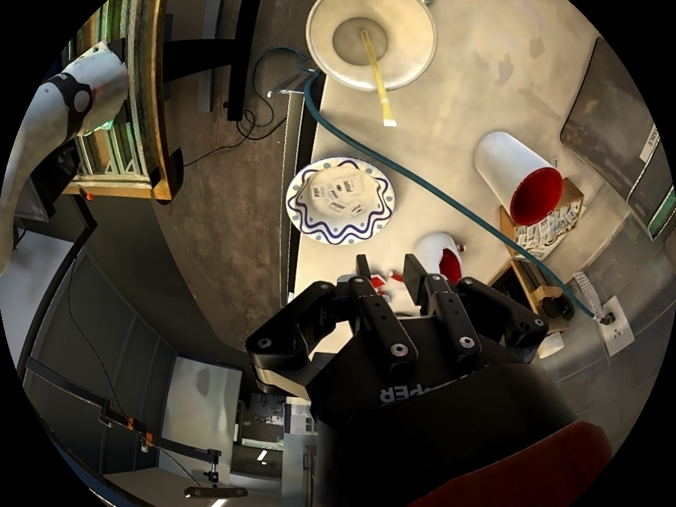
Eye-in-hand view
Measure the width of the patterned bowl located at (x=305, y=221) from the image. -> 146 mm.
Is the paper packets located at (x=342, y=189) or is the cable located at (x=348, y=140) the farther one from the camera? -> The paper packets.
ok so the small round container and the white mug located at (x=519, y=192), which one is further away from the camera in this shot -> The small round container.
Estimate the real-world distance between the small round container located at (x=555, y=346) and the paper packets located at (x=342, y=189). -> 534 mm.
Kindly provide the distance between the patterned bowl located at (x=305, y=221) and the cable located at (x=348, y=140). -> 141 mm.
